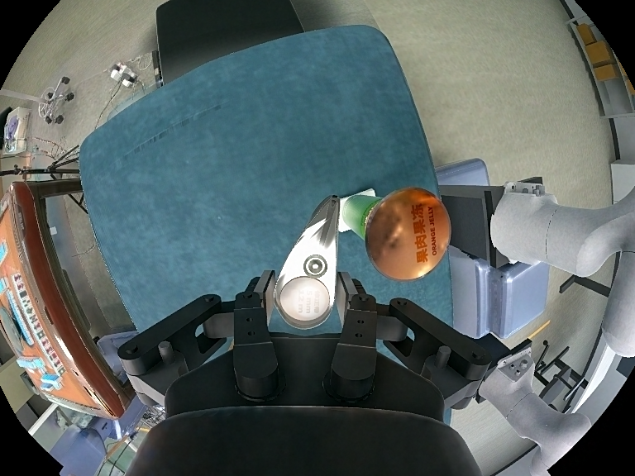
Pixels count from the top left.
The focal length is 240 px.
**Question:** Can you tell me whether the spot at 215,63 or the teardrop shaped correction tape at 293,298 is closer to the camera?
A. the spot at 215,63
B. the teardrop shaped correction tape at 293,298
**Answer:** B

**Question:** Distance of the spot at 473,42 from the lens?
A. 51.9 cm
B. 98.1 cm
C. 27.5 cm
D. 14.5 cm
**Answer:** B

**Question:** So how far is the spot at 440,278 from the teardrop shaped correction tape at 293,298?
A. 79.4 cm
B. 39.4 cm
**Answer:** B

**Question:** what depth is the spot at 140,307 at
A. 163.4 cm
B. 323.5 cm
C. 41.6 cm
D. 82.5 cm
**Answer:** C

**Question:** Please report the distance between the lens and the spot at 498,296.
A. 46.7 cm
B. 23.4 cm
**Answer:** A

